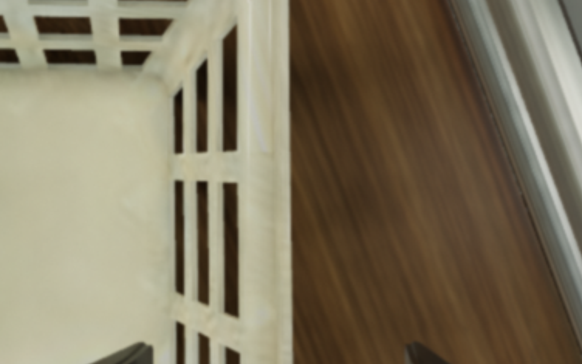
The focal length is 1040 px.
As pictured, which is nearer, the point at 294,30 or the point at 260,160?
the point at 260,160

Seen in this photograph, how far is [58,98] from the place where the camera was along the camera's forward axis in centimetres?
23.9

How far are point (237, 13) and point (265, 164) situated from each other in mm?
29

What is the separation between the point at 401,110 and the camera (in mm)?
250

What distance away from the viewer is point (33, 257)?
23.8cm

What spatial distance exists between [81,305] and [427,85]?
0.096 metres

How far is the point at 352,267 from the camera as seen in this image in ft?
0.818

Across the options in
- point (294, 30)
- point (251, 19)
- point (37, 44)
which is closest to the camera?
point (251, 19)

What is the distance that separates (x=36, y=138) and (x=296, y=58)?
0.205 ft

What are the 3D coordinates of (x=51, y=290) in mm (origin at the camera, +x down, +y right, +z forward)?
(24, -54, 239)

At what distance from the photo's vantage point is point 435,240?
0.826 ft

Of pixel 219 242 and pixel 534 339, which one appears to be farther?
pixel 534 339

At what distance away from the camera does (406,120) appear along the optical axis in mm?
251

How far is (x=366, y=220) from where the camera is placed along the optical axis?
0.250m

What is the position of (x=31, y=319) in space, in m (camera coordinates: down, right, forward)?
(0.031, -0.058, 0.239)

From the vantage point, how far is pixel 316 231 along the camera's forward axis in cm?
24.8

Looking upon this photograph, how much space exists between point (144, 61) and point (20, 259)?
0.173 feet
